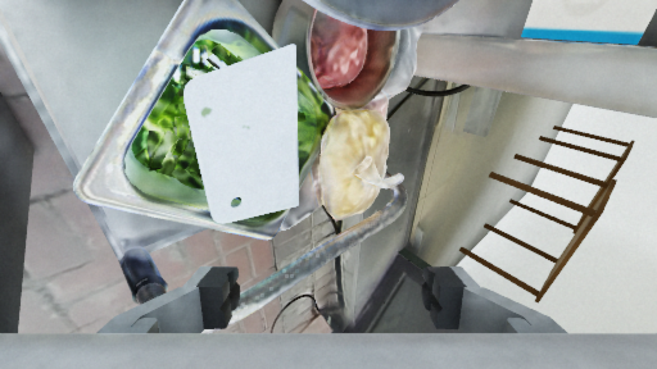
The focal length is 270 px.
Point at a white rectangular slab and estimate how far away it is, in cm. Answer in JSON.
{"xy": [250, 154], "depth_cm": 22.0}
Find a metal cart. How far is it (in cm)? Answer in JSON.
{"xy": [374, 222], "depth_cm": 31.9}
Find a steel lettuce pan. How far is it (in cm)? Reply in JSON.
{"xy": [105, 181], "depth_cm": 16.2}
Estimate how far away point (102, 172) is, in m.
0.16
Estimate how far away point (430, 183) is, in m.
1.56
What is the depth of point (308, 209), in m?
0.31
